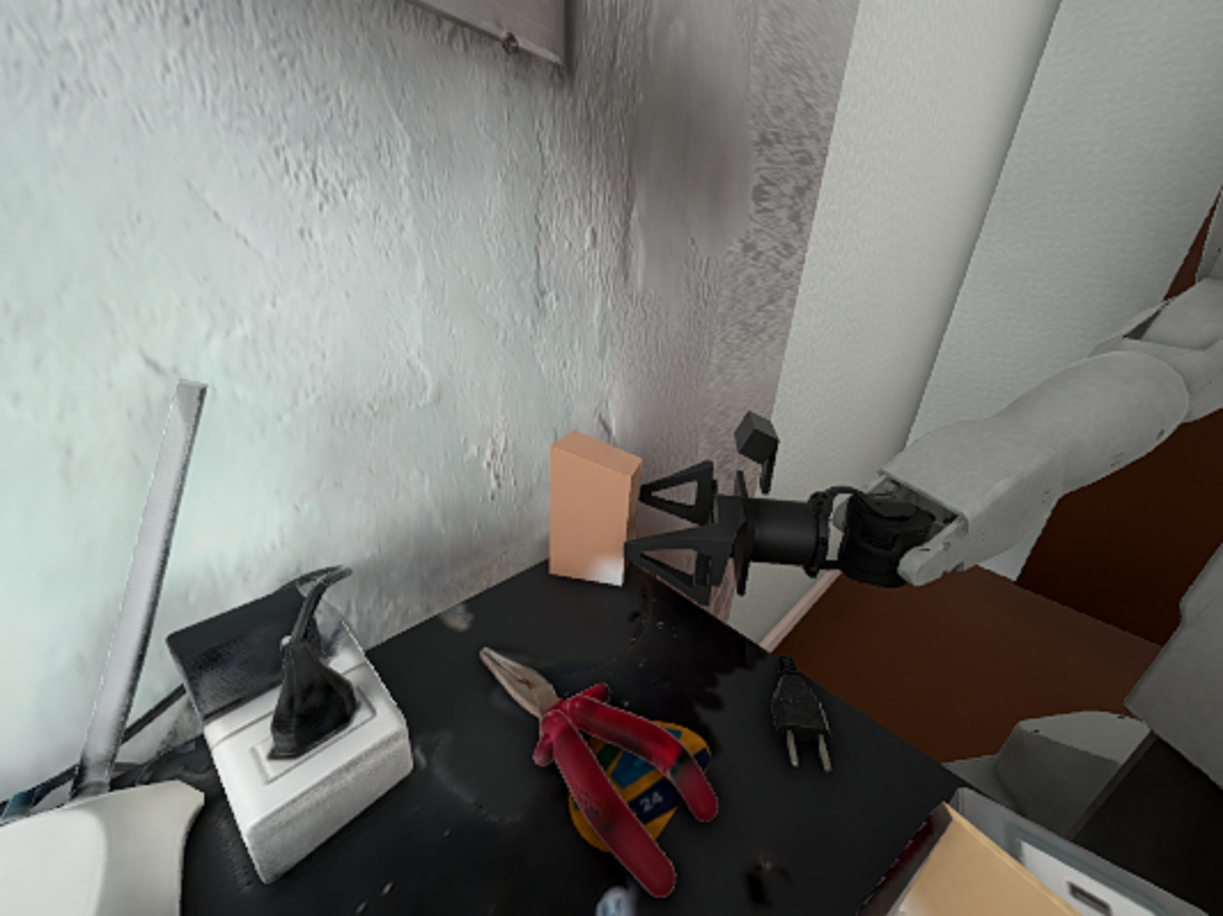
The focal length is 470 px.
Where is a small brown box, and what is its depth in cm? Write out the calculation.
Pixel: (600, 531)
Edges: (585, 579), (598, 440)
Apparent span = √((598 - 585)² + (579 - 440)²) = 140 px
Real span ≈ 12.2 cm
Distance = focal length × real span / apparent span = 470 × 12.2 / 140 = 41.0 cm
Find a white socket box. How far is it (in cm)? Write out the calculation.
Pixel: (306, 705)
Edges: (252, 599), (343, 825)
Apparent span = √((343 - 252)² + (825 - 599)²) = 244 px
Real span ≈ 12.2 cm
Distance = focal length × real span / apparent span = 470 × 12.2 / 244 = 23.5 cm
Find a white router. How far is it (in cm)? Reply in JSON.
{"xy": [99, 866], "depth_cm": 19.0}
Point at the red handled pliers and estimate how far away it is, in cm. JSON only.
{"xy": [652, 868], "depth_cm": 21.5}
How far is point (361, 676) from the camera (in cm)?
26.3
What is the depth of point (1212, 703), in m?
0.42
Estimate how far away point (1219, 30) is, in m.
1.16
